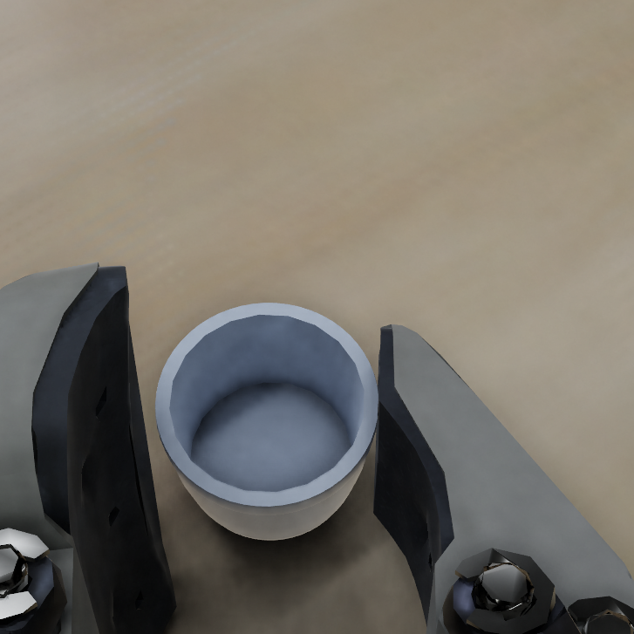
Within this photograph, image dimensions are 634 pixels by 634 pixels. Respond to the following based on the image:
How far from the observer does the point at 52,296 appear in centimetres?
9.7

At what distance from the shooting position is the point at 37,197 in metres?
0.17

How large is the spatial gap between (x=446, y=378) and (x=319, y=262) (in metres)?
0.06

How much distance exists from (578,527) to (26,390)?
55 millimetres

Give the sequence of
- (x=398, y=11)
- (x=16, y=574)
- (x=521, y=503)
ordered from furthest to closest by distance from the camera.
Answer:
1. (x=398, y=11)
2. (x=521, y=503)
3. (x=16, y=574)

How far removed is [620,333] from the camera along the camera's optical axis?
16.3 cm

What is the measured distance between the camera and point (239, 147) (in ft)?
0.59

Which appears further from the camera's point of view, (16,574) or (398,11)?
(398,11)

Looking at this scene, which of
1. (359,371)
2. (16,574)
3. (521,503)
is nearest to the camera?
(16,574)

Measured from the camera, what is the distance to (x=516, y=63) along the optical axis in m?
0.19

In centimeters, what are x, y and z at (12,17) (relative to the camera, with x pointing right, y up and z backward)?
(-5.9, 5.8, -19.5)

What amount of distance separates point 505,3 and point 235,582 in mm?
124

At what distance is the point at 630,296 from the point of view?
0.17 meters

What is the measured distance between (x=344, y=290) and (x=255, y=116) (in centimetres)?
4.0

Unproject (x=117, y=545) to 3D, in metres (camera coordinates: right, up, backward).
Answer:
(-0.023, -0.027, -0.117)

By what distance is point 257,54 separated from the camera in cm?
19.1

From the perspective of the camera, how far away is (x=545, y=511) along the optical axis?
102 millimetres

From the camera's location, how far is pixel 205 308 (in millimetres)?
164

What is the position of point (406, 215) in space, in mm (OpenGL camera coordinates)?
(15, 17, -173)

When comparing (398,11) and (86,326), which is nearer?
(86,326)

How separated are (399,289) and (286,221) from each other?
23 millimetres

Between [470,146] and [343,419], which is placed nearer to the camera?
[343,419]

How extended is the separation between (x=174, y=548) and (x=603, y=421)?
0.07m
